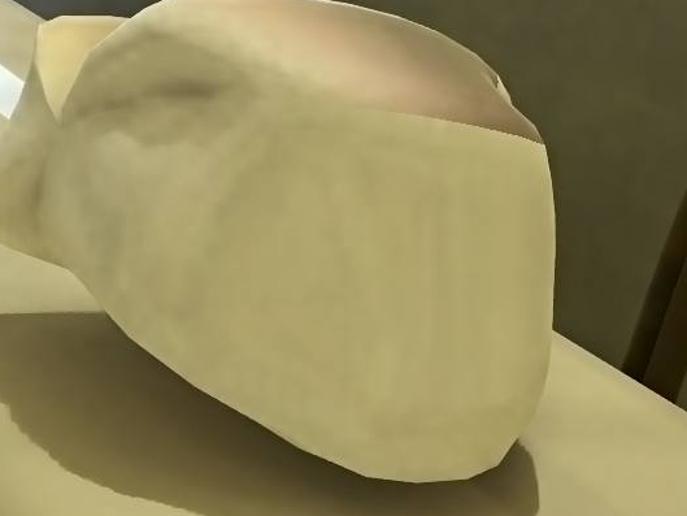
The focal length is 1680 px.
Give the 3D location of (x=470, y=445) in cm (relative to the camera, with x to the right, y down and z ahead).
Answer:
(1.1, 1.6, 14.5)

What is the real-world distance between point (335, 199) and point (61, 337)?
4.1 centimetres

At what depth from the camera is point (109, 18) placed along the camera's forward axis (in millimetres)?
170

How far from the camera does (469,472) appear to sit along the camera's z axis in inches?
5.74

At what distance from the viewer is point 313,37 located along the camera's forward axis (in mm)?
148

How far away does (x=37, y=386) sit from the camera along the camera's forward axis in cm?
15.3

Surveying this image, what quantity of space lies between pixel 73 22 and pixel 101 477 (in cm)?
5.1

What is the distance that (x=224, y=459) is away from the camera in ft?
0.48

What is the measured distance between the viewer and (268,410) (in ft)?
0.46

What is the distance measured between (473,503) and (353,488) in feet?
0.04

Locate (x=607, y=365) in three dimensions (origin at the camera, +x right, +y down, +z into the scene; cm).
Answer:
(3.2, 1.3, 20.3)

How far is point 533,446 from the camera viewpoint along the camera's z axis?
0.17m

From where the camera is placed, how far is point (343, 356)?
0.14 m

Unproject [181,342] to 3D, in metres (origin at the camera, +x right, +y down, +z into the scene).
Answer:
(-0.013, 0.007, 0.137)

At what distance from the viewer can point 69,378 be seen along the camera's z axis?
15.7 cm
